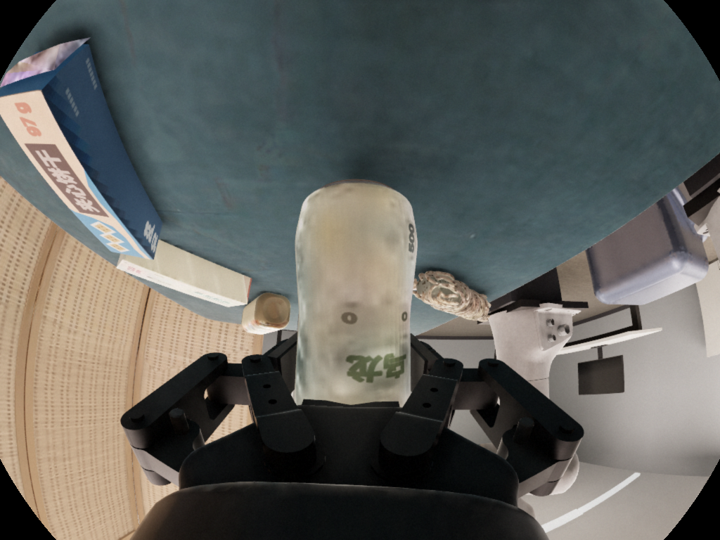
(1) How far is the white toothpaste box at (188, 265) from the fingertips, broken down into sideways, up-down and forward-back? In inches, please. Don't use digits.
Solution: left: eight inches, up: one inch and forward: six inches
